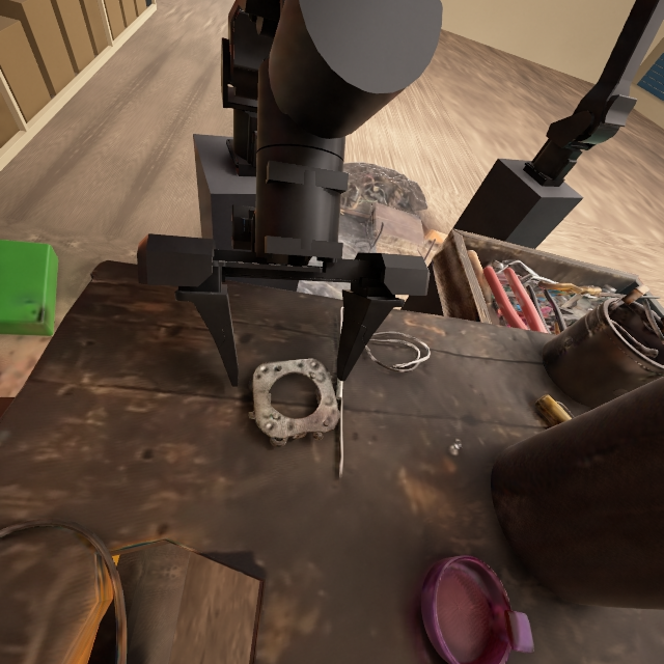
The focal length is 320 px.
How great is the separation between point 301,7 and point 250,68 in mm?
264

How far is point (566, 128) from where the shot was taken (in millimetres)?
594

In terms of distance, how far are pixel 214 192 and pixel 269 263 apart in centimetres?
16.1

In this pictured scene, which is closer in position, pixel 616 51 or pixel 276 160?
pixel 276 160

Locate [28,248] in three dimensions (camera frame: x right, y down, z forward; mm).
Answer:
(-547, -151, 582)

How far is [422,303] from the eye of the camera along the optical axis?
0.99 meters

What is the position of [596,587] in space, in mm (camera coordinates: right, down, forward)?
(155, 150, 189)

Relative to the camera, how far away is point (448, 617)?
7.64 inches

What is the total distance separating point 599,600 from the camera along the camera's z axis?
196 millimetres

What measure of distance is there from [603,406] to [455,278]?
339 millimetres

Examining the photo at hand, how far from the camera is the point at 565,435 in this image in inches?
8.25

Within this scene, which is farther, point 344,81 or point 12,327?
point 12,327

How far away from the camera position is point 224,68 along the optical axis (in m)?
0.32

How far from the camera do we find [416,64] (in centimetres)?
12.4

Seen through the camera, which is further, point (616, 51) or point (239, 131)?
point (616, 51)

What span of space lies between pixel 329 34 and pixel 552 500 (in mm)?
264

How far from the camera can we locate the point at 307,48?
116 millimetres

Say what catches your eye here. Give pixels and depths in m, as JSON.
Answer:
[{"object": "purple plastic cap", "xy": [476, 612], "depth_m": 0.199}, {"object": "grey metal plate", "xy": [281, 368], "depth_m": 0.250}, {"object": "red handled pliers", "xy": [537, 323], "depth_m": 0.476}]
